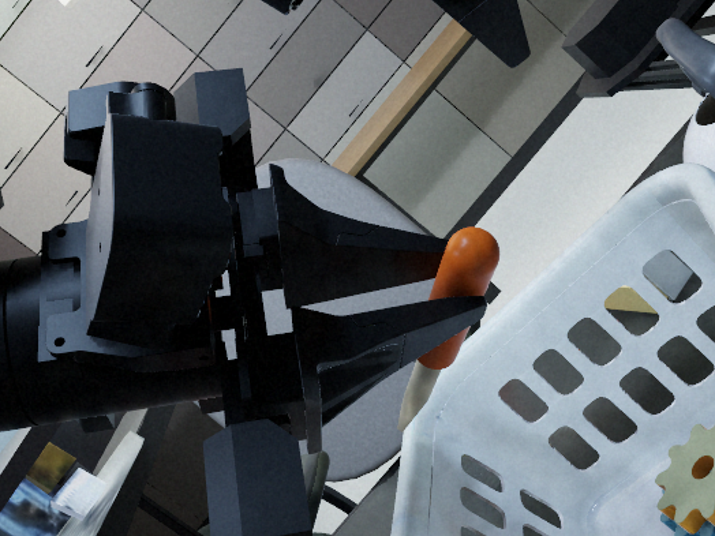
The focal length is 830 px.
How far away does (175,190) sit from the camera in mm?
220

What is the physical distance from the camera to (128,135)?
0.224 metres

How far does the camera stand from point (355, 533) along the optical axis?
693mm

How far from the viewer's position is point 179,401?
0.280 meters

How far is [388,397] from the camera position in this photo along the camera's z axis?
4.388 ft

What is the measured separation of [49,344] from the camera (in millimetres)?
248

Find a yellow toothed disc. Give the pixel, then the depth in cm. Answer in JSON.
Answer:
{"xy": [703, 503], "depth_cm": 34.6}

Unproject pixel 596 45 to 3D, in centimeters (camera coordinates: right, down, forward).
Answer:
(24.6, -22.9, 83.9)

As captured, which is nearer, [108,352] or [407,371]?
[108,352]

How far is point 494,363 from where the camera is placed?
429 mm

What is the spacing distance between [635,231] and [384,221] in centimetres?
92.8

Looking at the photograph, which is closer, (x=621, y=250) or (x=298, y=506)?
(x=298, y=506)

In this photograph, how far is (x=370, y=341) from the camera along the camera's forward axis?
27.1 centimetres

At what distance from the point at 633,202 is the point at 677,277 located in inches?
6.17

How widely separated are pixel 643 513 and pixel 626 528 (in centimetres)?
1.1

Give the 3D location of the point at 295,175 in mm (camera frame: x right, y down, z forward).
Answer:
(-98, -147, 1307)

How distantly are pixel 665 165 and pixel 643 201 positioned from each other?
0.310 m

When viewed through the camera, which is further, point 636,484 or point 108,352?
point 636,484
